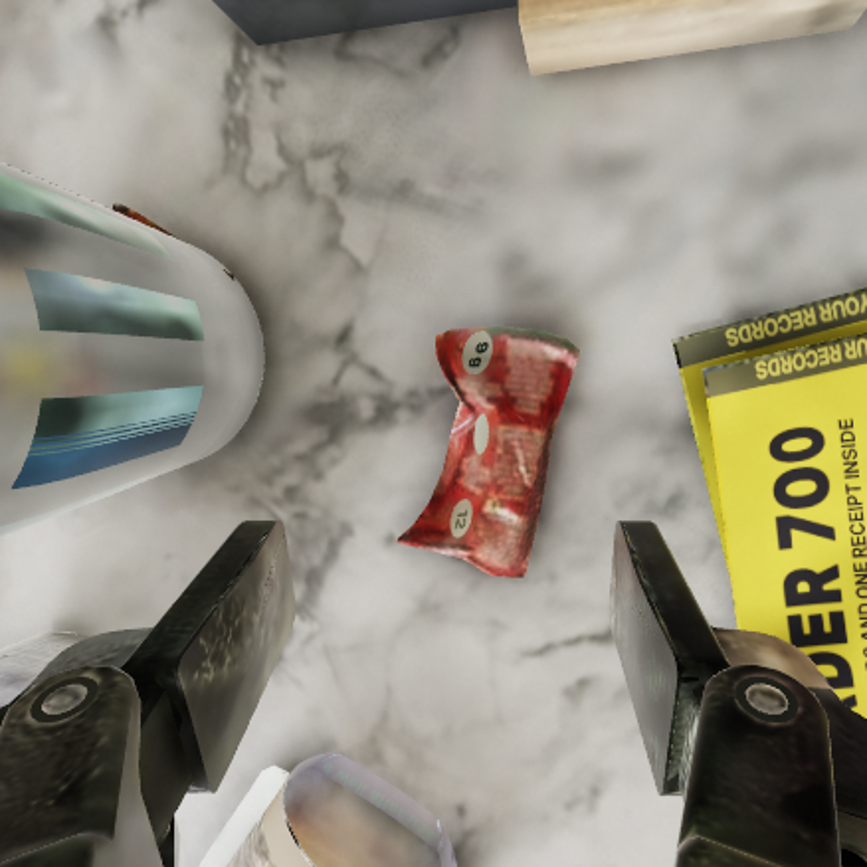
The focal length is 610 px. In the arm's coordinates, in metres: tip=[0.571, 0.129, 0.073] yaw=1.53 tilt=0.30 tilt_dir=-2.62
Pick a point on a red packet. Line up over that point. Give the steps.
Red packet: at (474, 525)
Where the gripper would land: (491, 501)
Error right in the image ≈ -0.005 m
Error up in the image ≈ -0.006 m
Image right, in the arm's axes = (cos(yaw), sin(yaw)) = (cos(1.53), sin(1.53)) = (0.041, 0.999)
Image up, in the arm's axes = (-sin(yaw), cos(yaw)) = (-0.999, 0.041)
Move = error right × image right + error up × image up = -0.005 × (0.041, 0.999) + (-0.006) × (-0.999, 0.041) = (0.006, -0.005) m
Target = tip + move = (0.571, 0.129) + (0.006, -0.005) = (0.577, 0.124) m
Distance to move = √(0.006² + (-0.005)²) = 0.008 m
Lined up already (within 0.02 m)? 0.008 < 0.02, so yes
